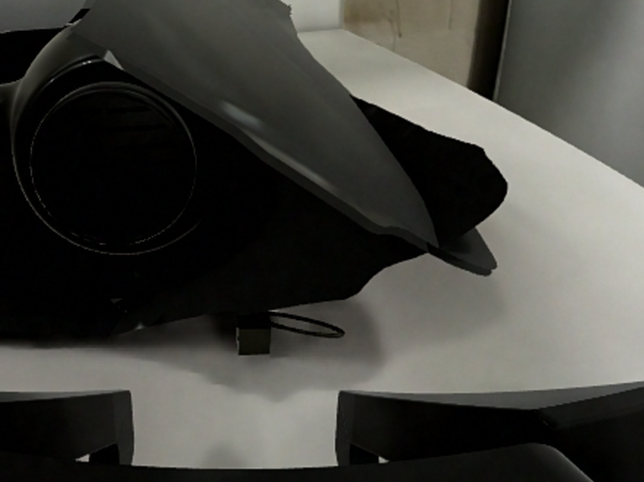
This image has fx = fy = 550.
For alignment with the black hair dryer located at x=104, y=184, how should the TCP move across and up or down in its own frame (m)?
left: 0.038 and up: 0.048
Quick one: fingertip distance to the spot at pixel x=293, y=245 (m)?
0.069
The black hair dryer located at x=104, y=184 — how far ahead of the fingertips along the approach axis (m)?
0.048
